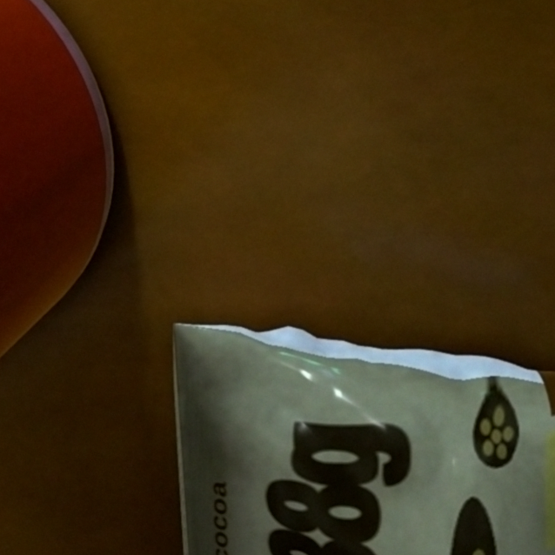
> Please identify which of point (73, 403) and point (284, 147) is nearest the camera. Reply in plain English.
Point (284, 147) is closer.
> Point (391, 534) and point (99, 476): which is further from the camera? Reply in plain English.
It's point (99, 476).
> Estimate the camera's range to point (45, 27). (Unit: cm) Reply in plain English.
That's 10.8 centimeters.
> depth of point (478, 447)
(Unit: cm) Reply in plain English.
I'd say 9.7 centimeters.
